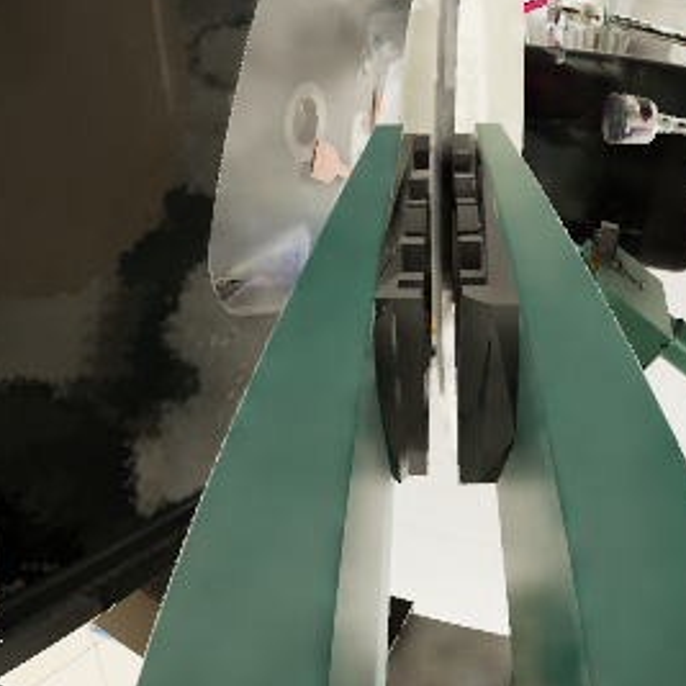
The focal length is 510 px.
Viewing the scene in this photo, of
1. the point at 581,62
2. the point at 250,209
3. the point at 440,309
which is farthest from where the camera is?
the point at 581,62

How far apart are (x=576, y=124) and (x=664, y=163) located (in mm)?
143

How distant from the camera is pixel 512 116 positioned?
0.24 metres

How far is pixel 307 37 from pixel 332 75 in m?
0.07

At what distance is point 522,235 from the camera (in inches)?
1.64

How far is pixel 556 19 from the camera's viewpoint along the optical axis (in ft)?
1.43

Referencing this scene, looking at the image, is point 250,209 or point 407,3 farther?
point 407,3

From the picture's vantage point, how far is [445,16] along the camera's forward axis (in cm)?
5.8

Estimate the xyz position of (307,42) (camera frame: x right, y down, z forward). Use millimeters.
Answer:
(-47, -299, 455)

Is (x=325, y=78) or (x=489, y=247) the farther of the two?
(x=325, y=78)

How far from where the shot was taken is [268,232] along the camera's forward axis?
49.4cm

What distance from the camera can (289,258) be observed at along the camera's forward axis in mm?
543

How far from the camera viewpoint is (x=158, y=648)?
0.02 m

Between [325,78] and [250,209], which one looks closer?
[250,209]

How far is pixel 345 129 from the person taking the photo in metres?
0.59

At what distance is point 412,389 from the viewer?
4.3cm

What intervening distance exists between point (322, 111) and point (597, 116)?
408 millimetres

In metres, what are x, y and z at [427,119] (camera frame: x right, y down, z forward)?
(0.017, -0.046, 0.097)

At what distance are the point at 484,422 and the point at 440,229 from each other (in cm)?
3.4

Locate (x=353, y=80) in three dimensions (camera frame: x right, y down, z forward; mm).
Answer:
(4, -318, 569)

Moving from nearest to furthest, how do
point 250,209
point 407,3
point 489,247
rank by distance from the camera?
point 489,247
point 250,209
point 407,3

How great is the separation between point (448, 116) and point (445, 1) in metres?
0.02
